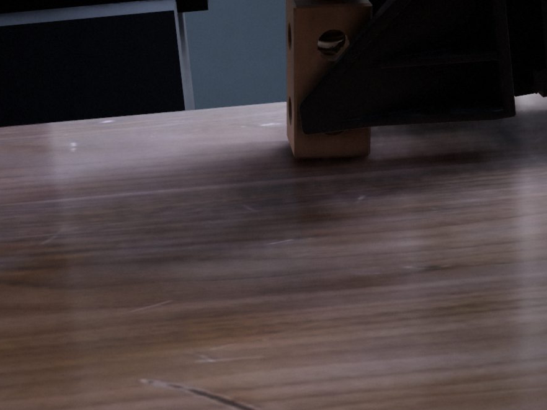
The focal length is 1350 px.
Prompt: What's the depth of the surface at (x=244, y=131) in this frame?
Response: 57.8cm.

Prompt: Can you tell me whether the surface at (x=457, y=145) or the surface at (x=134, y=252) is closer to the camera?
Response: The surface at (x=134, y=252).

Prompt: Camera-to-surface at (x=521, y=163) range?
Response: 51.0cm.

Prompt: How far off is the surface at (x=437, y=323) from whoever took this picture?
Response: 38.8cm.

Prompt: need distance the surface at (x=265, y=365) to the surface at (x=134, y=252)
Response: 10.2cm.

